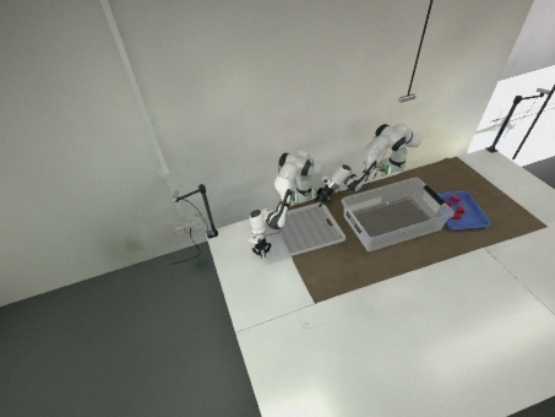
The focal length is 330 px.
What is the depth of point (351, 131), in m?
2.940
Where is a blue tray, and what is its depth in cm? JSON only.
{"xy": [467, 202], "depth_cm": 230.7}
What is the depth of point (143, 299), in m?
2.955
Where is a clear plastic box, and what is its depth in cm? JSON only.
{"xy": [376, 215], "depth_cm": 233.2}
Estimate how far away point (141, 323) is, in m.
2.800
